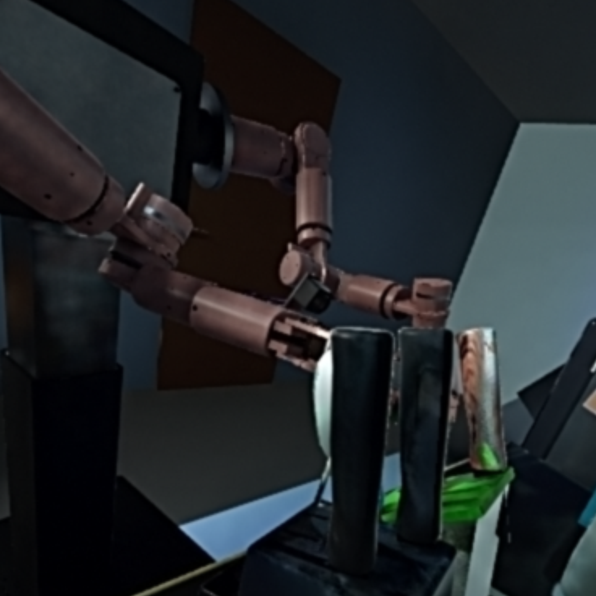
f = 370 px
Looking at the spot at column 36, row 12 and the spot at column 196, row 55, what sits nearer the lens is the spot at column 36, row 12.
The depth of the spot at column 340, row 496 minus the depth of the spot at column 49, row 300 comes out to -494 millimetres.
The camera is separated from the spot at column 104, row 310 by 693 millimetres.
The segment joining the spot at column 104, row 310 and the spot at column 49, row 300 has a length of 79 millimetres.
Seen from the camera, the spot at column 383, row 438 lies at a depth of 137 millimetres.
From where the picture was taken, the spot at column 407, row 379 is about 164 millimetres away.
